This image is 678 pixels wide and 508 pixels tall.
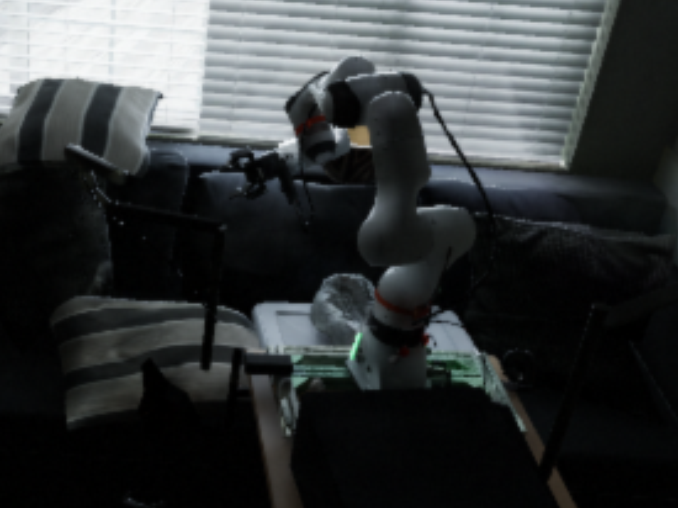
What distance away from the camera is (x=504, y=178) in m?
3.27

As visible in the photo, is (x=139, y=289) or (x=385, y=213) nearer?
(x=385, y=213)

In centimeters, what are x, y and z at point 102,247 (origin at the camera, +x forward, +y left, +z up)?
(278.3, 64.8, 1.7)

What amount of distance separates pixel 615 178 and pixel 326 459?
1.89m

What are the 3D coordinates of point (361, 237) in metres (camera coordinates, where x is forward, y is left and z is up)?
(2.093, -0.042, 0.032)

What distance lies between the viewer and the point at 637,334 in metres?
3.03

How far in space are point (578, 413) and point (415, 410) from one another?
1.03 meters

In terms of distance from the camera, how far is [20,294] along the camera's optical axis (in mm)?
2605

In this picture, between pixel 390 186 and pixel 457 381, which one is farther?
pixel 457 381

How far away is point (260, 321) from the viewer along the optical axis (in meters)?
2.74

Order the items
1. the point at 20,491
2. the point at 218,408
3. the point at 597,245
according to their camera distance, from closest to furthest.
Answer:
the point at 218,408
the point at 20,491
the point at 597,245

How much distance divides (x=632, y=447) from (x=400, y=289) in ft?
3.14

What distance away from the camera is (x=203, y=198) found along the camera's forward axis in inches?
117.15

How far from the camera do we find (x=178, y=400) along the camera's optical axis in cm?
210.2

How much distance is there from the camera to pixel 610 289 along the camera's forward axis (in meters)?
2.91

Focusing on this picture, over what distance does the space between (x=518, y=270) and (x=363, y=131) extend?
2.121ft

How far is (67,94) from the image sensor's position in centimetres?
274.4
